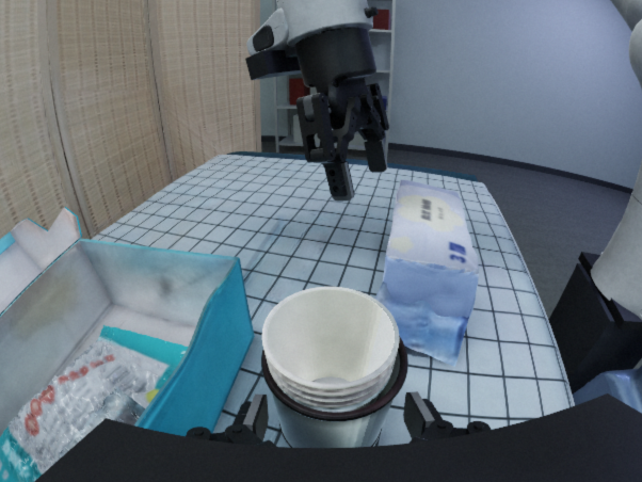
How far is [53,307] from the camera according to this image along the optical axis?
0.24 metres

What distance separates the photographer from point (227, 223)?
0.51 meters

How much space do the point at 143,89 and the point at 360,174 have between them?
0.73m

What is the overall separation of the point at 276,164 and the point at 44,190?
1.808ft

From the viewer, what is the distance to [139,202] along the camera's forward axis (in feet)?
2.85

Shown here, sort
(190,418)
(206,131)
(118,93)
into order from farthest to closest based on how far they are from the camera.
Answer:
(206,131)
(118,93)
(190,418)

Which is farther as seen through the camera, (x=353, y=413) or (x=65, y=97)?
(x=65, y=97)

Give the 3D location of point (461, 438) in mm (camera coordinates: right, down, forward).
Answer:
(21, 29, 38)

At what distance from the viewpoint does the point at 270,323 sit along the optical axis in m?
0.17

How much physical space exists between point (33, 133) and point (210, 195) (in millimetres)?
416

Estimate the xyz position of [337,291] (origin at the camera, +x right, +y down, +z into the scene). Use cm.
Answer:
(1.0, 3.1, 19.2)

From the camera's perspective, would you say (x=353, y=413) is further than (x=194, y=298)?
No

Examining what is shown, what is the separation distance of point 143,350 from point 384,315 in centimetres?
22.6

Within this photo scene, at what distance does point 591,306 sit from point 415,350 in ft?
1.06

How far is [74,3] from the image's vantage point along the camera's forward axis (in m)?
0.42

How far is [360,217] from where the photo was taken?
20.87 inches

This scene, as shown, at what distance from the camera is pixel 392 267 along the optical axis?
269 millimetres

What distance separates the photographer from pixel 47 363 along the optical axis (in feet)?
0.72

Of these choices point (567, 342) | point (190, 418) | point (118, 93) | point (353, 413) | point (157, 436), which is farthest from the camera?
point (118, 93)

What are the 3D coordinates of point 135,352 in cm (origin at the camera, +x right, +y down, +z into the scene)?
(-17.0, 10.2, 24.6)

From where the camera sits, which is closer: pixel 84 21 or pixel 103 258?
pixel 103 258

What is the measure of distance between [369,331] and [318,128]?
166 millimetres

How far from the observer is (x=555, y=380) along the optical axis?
0.783 ft
